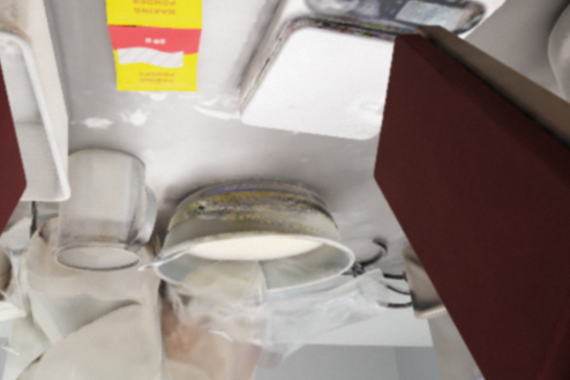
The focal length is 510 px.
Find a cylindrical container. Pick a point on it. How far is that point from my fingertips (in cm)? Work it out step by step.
Where the fingertips would meet: pixel (199, 113), depth ≈ 7.5 cm
Cylindrical container: pixel (100, 174), depth ≈ 50.5 cm
Ahead = object depth − fingertip depth = 50.5 − 7.5 = 43.0 cm
Right of the fingertips ≈ -11.3 cm
Down from the fingertips ≈ 3.9 cm
Straight-line distance = √(ahead² + right² + down²) = √(43.0² + (-11.3)² + 3.9²) = 44.6 cm
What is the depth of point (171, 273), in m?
0.676
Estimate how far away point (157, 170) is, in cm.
57.0
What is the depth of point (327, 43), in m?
0.334
